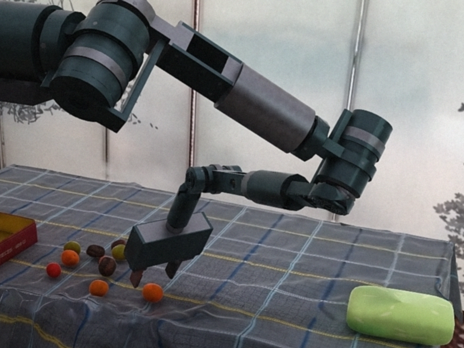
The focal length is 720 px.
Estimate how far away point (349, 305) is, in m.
1.39
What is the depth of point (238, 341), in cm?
133.7
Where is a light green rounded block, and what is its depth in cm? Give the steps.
Pixel: (435, 329)
Edges: (347, 306), (454, 324)
Size in pixels = √((454 - 347)² + (324 - 306)²) = 109 px
Physical size ≈ 19.6 cm
Depth = focal length × physical size / size in pixels = 720 × 19.6 / 109 = 129.5 cm
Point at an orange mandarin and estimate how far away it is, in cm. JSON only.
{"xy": [155, 293], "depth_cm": 143.3}
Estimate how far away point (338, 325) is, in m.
1.40
